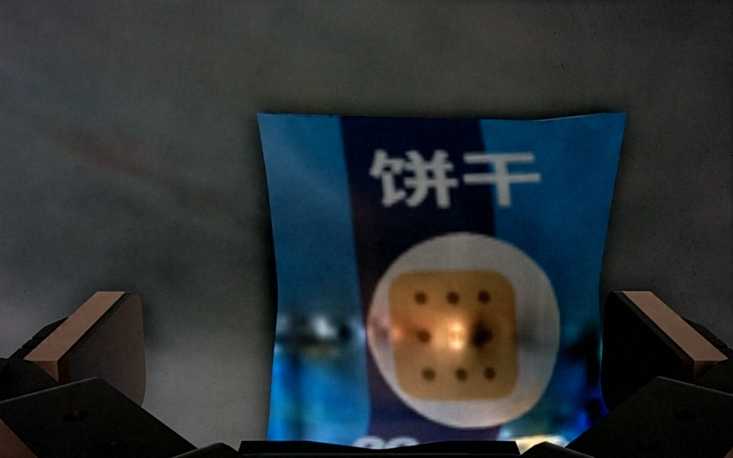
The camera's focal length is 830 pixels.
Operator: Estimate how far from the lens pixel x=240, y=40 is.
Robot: roughly 156 millimetres
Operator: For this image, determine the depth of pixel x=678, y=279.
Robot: roughly 166 millimetres
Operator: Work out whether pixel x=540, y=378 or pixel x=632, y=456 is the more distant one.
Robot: pixel x=540, y=378
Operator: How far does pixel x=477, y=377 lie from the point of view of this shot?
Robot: roughly 160 millimetres
